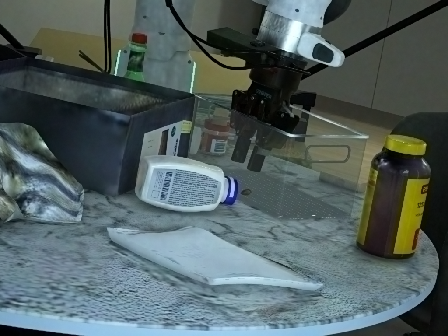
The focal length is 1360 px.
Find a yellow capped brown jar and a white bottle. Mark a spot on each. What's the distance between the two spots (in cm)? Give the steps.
Yellow capped brown jar: at (377, 230), depth ≈ 181.5 cm
White bottle: at (152, 184), depth ≈ 185.4 cm
Difference in the image plane ≈ 30.7 cm
Depth difference = 185.4 − 181.5 = 3.9 cm
Total distance = √(difference in the image plane² + depth difference²) = √(30.7² + 3.9²) = 30.9 cm
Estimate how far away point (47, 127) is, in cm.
192.6
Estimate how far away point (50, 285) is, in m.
1.498
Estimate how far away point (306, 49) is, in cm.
195.3
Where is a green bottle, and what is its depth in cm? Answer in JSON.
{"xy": [138, 52], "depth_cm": 221.1}
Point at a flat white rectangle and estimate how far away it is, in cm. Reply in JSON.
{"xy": [191, 260], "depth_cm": 162.4}
